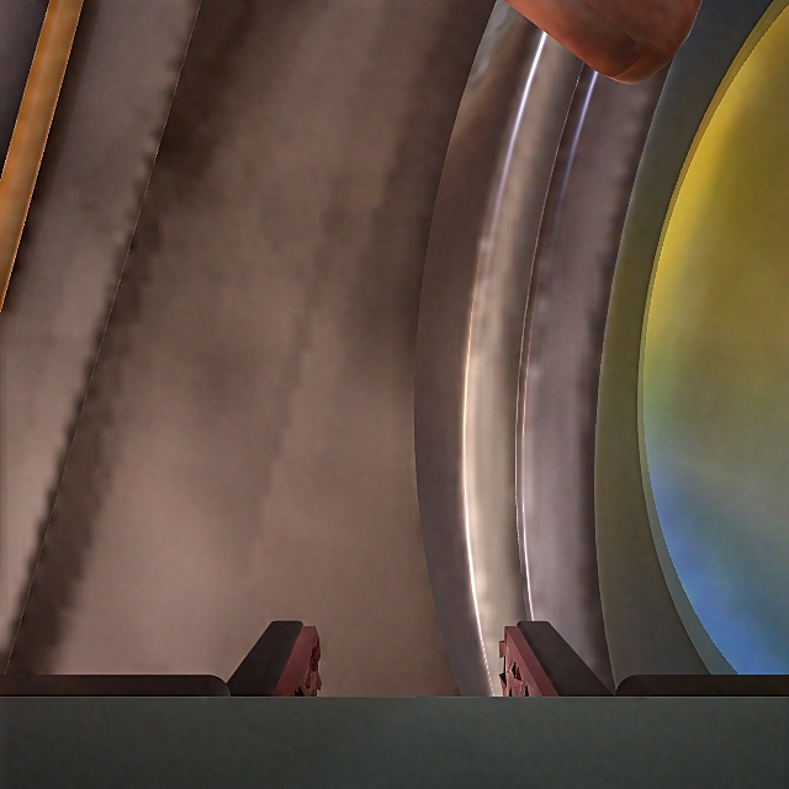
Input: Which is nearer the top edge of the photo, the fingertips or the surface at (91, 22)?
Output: The surface at (91, 22) is nearer the top of the photo than the fingertips.
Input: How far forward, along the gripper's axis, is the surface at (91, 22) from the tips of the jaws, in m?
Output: About 0.073 metres.
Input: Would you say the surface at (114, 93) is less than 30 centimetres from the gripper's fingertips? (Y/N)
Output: Y.
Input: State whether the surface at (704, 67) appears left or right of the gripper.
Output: That's right.
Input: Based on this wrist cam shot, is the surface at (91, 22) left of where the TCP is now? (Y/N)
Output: Y.
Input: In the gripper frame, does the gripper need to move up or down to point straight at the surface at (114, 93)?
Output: In the gripper frame, pointing straight at the surface at (114, 93) requires the gripper to move up.
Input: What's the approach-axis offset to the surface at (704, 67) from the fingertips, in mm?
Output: 186 millimetres ahead.
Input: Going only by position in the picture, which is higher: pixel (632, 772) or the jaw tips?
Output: The jaw tips are higher in the picture.
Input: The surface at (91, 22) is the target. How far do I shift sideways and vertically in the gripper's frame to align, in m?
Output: It's 0.076 metres to the left and 0.138 metres up in the gripper's frame.
